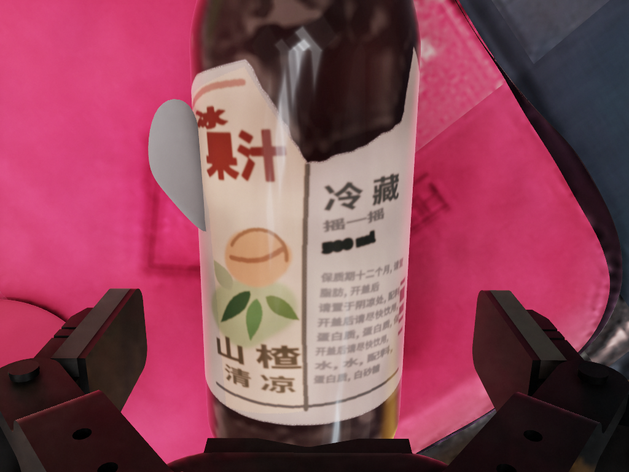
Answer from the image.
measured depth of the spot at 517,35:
20.3 centimeters
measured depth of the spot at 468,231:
22.2 centimeters
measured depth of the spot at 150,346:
23.7 centimeters
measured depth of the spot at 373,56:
14.2 centimeters
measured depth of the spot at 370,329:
16.6 centimeters
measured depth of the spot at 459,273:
22.7 centimeters
